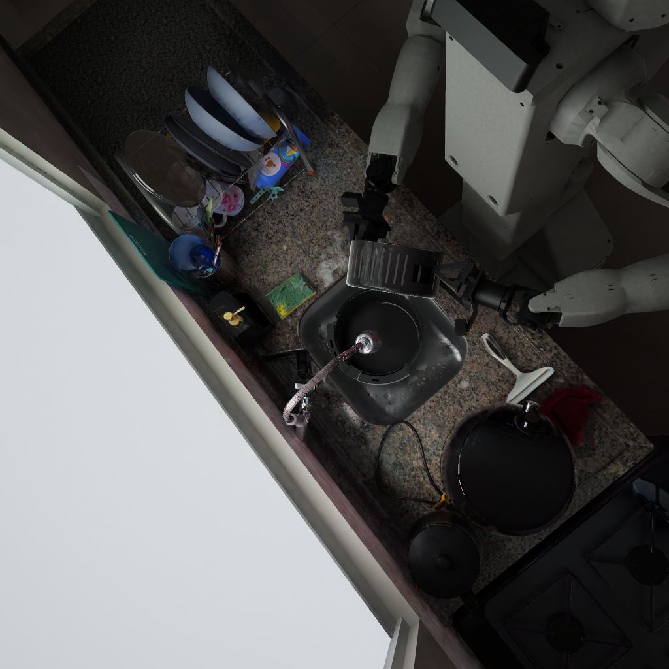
i need the depth for the black kettle at column 446, row 570
Round it.
1.2 metres

Compute the norm of the vector from the light blue dish at column 231, row 98 to the black kettle at column 446, row 570. Round it.
1.1 metres

distance from camera to the light blue dish at column 231, row 98? Round it.
1.3 metres

please estimate depth for the black soap dispenser caddy at column 254, row 327
Round it.
1.4 metres

Is the gap between the camera and the flexible faucet spout at column 362, row 342 smaller than 3 metres? (Y/N)
Y

Please give distance of the black soap dispenser caddy at column 254, row 327 from the glass pan lid at column 159, row 156. Round it.
0.5 metres

How much distance separates the camera from the wire dish rack at column 281, row 116? Round it.
1.3 metres

